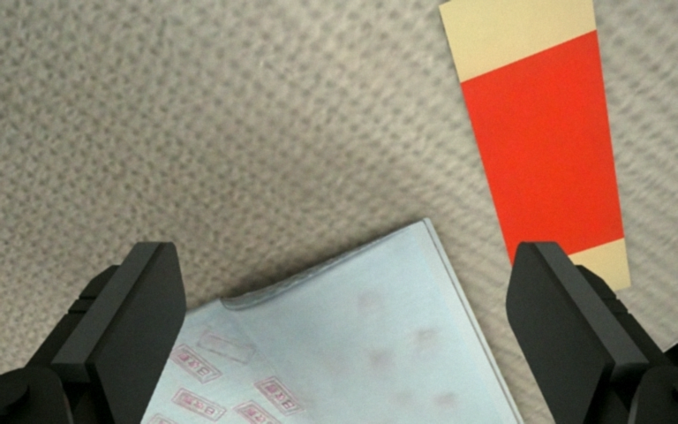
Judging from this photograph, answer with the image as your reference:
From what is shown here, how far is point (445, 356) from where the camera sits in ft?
1.05

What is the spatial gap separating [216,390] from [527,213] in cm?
25.1

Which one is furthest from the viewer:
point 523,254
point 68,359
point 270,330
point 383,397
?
point 383,397

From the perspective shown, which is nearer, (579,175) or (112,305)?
(112,305)

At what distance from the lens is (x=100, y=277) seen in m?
0.10

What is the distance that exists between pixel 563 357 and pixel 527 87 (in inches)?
7.46

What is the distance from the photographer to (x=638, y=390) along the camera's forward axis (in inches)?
2.58

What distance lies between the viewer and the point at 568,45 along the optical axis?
231mm

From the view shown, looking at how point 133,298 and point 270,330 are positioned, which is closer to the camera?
point 133,298

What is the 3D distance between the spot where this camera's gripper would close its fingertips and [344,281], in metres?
0.18

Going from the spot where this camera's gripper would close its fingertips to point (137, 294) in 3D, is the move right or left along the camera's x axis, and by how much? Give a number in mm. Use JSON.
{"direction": "left", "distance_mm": 38}

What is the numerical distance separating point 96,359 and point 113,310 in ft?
0.04

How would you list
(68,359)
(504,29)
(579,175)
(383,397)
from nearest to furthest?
(68,359), (504,29), (579,175), (383,397)

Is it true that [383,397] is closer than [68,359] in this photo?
No

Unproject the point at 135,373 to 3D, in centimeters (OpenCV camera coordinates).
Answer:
(-3.6, 2.9, 8.4)

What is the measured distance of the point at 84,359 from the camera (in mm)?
71

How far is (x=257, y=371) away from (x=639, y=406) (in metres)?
0.31

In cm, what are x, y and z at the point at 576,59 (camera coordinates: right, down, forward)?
(11.8, -7.6, 23.4)

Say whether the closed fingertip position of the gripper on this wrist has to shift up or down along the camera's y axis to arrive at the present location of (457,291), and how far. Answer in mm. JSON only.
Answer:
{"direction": "down", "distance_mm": 37}

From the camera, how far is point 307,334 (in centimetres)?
29.7

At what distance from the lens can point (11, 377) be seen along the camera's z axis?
67mm

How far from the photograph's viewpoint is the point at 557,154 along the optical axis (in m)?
0.26

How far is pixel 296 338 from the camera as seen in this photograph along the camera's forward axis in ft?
0.98

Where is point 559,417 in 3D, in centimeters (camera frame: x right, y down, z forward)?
(4.0, 3.7, 8.5)

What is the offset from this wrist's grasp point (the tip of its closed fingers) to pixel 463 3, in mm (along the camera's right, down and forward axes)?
(57, -112, 112)

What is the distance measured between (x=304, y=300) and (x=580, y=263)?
0.17m

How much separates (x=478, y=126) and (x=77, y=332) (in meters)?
0.22
